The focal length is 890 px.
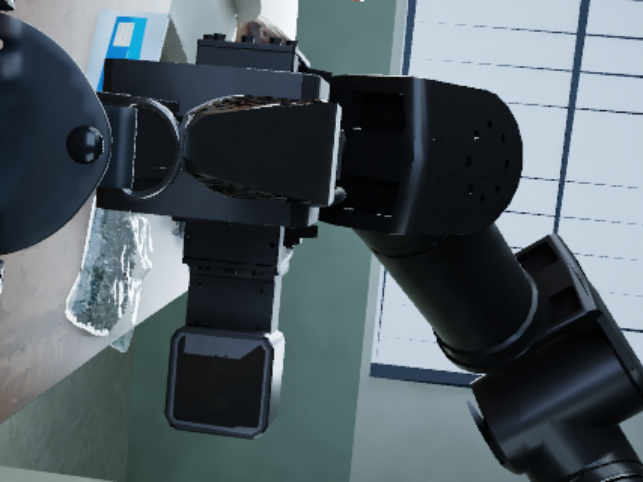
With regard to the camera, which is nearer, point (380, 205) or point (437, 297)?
point (380, 205)

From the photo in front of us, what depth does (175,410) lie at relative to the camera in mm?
388

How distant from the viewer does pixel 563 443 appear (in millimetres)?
618

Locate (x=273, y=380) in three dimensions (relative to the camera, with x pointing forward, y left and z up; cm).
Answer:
(38.7, 2.1, -6.1)

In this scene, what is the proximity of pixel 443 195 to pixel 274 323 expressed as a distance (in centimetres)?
10.9

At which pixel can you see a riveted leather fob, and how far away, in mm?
[17, 155], 189 mm

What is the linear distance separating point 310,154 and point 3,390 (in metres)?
0.45

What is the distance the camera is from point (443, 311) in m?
0.57

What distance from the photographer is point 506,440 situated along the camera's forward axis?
0.62 metres

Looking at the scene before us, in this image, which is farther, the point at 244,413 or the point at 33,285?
the point at 33,285

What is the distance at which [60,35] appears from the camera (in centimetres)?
62.6

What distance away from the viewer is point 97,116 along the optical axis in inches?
7.35

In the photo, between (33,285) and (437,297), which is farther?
(33,285)

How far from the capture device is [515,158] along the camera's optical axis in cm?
48.7

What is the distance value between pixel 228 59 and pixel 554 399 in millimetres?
366

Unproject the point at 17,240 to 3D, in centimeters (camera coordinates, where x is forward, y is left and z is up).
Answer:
(19.1, 6.6, 0.0)

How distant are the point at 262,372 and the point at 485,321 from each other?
0.785ft

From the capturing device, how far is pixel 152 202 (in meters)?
0.31
